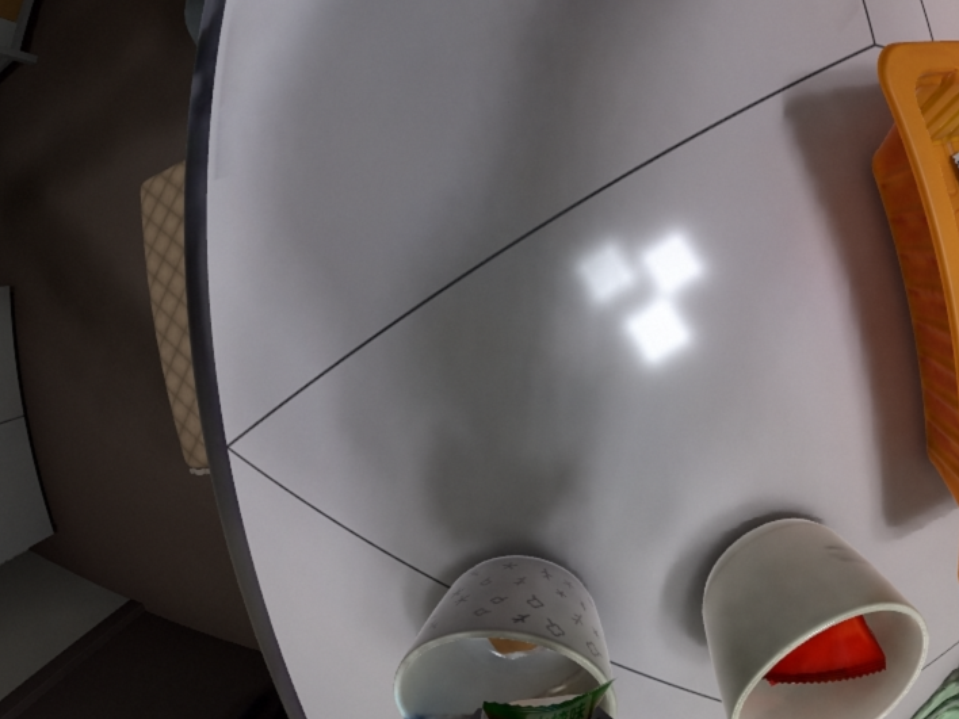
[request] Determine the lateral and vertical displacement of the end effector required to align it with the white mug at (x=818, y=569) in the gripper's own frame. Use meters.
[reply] 0.100m right, 0.018m up.
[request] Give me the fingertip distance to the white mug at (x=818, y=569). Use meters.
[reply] Roughly 0.109m.
